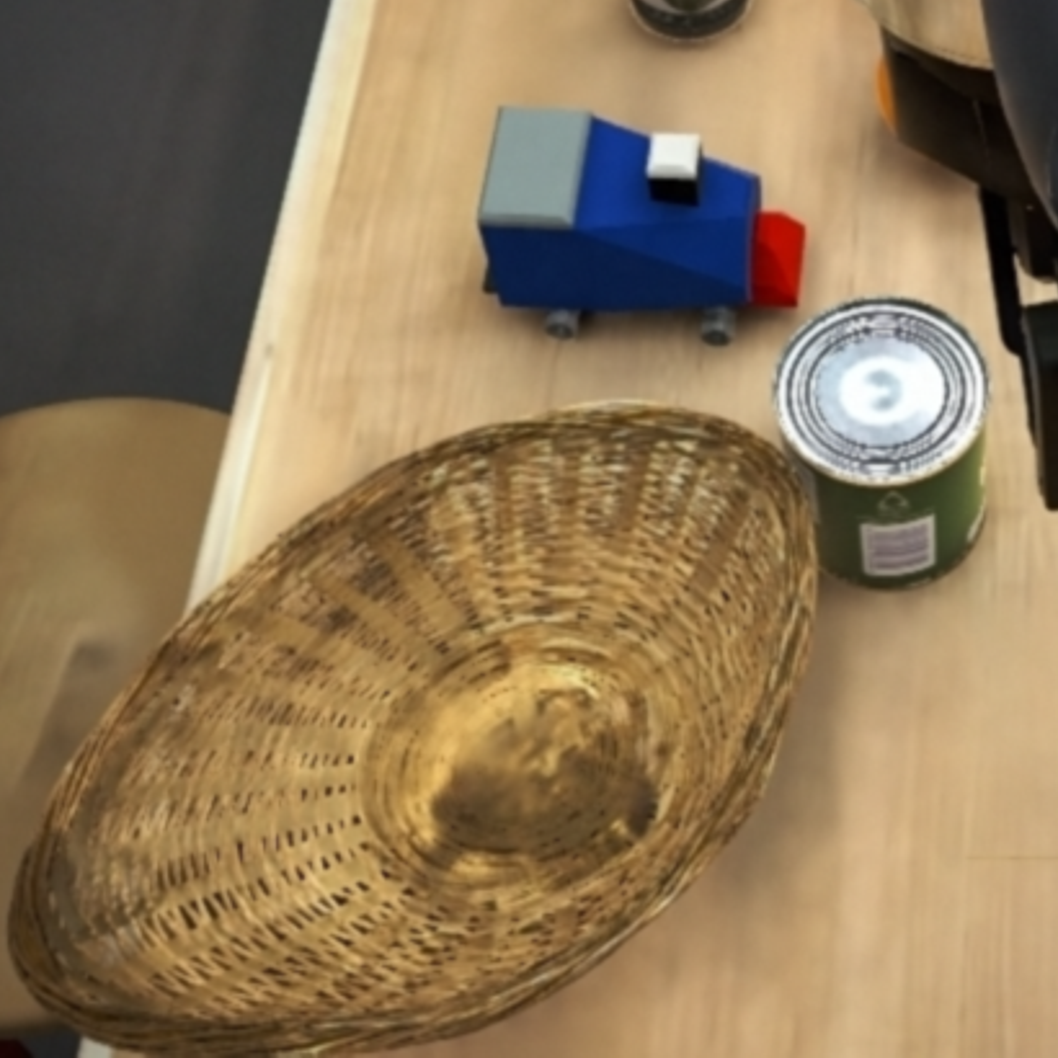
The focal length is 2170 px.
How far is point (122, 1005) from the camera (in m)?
0.60
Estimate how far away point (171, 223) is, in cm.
208.0
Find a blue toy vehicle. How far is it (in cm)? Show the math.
Pixel: (628, 199)
Opposite edges: (477, 220), (804, 235)
Size in the image = sqrt((804 - 477)^2 + (235 - 220)^2) = 327 px
Actual size ≈ 11.8 cm
Distance = focal length * actual size / size in the image = 2170 * 11.8 / 327 = 78.3 cm
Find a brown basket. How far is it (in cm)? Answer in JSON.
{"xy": [491, 726], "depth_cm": 69.4}
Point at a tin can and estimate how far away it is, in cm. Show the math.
Pixel: (919, 447)
Opposite edges: (881, 297), (881, 592)
Size in the image = 592 - 297 = 295 px
Actual size ≈ 9.8 cm
Distance = focal length * actual size / size in the image = 2170 * 9.8 / 295 = 72.1 cm
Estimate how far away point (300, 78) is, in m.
2.17
